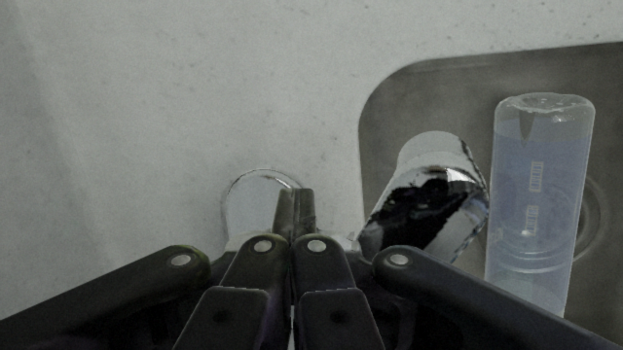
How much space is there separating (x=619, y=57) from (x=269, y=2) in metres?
0.30

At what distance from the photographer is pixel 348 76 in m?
0.23

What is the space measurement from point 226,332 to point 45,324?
0.03m

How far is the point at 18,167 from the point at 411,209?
25.0cm

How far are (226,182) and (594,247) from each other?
371 millimetres

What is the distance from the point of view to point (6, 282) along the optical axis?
0.24m

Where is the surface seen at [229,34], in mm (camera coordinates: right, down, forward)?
(-48, -82, 236)

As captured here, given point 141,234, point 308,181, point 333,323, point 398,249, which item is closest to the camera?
point 333,323

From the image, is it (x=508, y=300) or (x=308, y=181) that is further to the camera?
(x=308, y=181)

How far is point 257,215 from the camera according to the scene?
0.870ft

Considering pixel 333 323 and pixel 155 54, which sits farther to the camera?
pixel 155 54

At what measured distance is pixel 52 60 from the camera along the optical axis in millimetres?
260

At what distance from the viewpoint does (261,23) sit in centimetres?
23.0

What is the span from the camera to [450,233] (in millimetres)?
101

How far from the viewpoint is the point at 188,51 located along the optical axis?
0.24 metres

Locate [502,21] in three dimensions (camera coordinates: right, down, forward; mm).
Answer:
(99, -79, 210)

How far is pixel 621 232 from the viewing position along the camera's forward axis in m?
0.39
